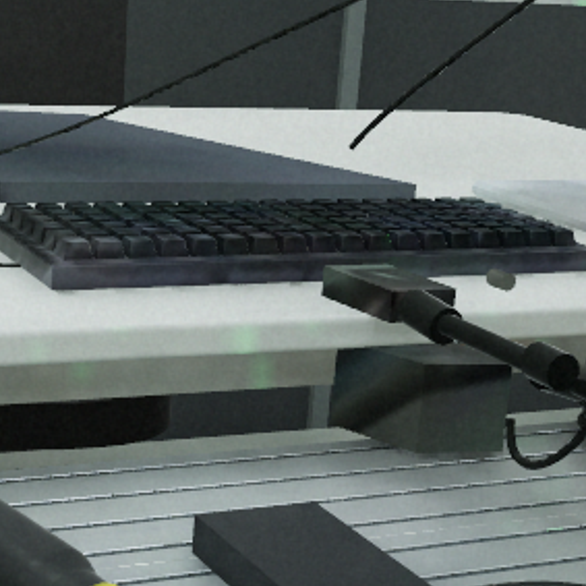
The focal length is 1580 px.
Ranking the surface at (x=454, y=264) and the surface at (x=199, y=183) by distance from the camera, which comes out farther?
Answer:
The surface at (x=199, y=183).
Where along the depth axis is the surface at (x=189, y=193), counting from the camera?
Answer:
About 111 centimetres.
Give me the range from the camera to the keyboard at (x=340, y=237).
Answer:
About 92 centimetres.
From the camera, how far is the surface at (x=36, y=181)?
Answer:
About 106 centimetres.
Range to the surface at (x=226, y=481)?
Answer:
About 78 centimetres.
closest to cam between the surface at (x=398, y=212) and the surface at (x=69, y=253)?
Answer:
The surface at (x=69, y=253).
